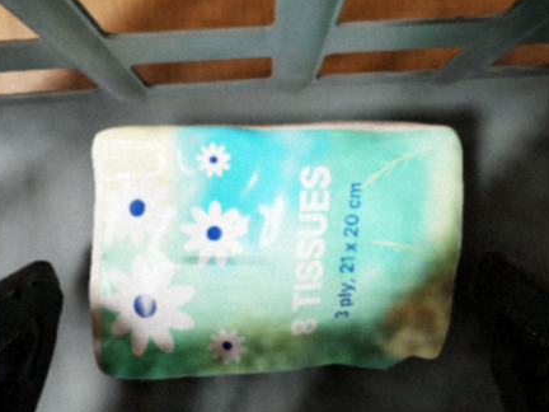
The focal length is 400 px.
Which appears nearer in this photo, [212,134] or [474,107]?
[212,134]

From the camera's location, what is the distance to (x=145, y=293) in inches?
3.08

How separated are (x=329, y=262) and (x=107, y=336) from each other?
47 millimetres

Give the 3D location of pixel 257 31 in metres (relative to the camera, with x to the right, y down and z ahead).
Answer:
(-0.003, -0.028, 0.062)

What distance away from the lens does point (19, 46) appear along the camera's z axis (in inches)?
2.41

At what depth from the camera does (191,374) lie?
8.4 cm

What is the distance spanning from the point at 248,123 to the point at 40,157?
2.15 inches

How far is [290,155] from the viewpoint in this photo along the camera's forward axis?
2.98 inches

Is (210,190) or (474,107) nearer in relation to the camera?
(210,190)

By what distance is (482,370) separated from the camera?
0.11 metres

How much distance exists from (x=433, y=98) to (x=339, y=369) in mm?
74

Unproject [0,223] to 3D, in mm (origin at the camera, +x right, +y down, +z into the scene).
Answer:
(-71, 4, 104)

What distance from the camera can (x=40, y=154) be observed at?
10.3 centimetres

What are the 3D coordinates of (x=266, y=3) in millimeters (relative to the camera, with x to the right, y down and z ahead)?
(-3, -68, 131)

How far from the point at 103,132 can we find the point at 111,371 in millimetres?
48

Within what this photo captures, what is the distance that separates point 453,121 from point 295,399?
0.08 metres

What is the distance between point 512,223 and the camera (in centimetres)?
10.9

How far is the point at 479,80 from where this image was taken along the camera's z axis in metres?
0.09

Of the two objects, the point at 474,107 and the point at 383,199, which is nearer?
the point at 383,199

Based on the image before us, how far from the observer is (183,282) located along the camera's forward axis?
78mm

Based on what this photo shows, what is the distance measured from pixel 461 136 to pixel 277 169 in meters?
0.06
